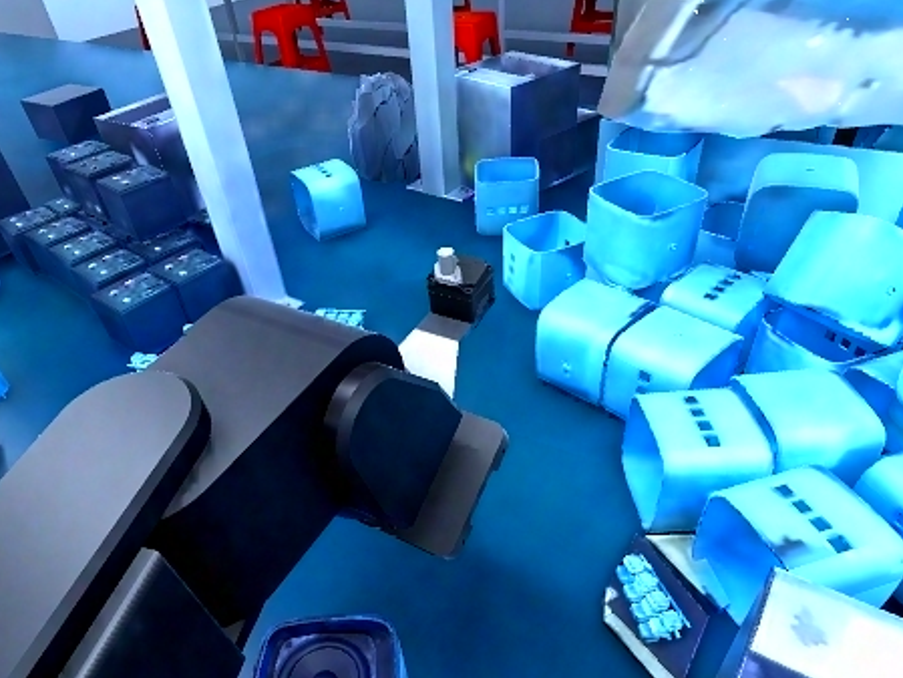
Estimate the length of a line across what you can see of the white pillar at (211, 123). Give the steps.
Physical size: about 5.5 cm
Edge pixels: (181, 134), (236, 115)
Size in pixels = sqrt((236 - 181)^2 + (134 - 115)^2) = 58 px
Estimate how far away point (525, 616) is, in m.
0.38
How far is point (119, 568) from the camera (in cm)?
14.0
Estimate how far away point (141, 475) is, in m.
0.15
